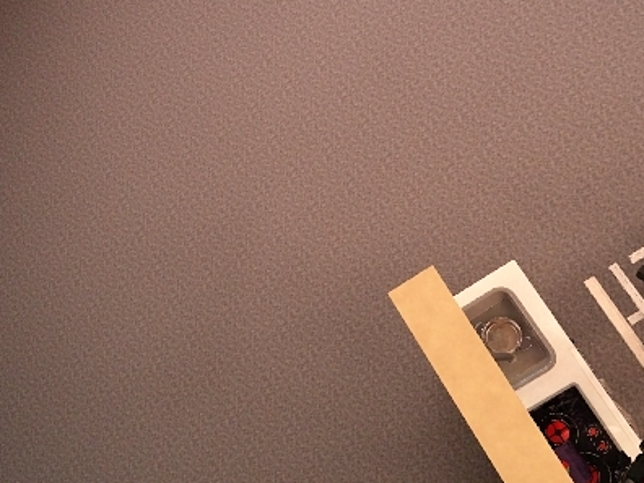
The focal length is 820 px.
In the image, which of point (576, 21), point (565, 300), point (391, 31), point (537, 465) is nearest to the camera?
point (537, 465)

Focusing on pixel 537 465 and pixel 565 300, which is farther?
pixel 565 300

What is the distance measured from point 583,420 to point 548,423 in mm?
79

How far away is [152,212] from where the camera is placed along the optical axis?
3.195 m

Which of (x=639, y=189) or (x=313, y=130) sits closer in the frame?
(x=639, y=189)

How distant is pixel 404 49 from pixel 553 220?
32.89 inches

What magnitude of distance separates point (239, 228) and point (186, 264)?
9.93 inches

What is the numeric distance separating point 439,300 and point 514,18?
1.577 meters

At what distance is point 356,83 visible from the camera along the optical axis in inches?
120.59

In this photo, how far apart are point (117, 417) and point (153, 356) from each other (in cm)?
26.4

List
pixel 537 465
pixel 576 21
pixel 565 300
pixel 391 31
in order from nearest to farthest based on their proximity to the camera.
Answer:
pixel 537 465 < pixel 565 300 < pixel 576 21 < pixel 391 31

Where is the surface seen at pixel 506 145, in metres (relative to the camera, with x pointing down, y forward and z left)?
(-0.331, 2.860, -0.634)

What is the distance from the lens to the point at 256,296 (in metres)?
3.002

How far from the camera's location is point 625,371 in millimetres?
2612

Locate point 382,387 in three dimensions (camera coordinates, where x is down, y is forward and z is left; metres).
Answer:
(0.498, 2.807, -0.206)

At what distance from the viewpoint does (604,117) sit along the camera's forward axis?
109.78 inches

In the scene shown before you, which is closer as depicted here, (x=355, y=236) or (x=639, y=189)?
(x=639, y=189)

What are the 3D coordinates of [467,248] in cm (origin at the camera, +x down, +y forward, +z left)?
(2.2, 282.5, -49.4)

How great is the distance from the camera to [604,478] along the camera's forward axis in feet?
6.480

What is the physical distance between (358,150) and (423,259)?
0.475 meters

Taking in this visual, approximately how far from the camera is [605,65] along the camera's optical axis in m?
2.822

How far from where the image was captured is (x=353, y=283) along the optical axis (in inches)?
114.55

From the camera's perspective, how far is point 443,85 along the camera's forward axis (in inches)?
116.85
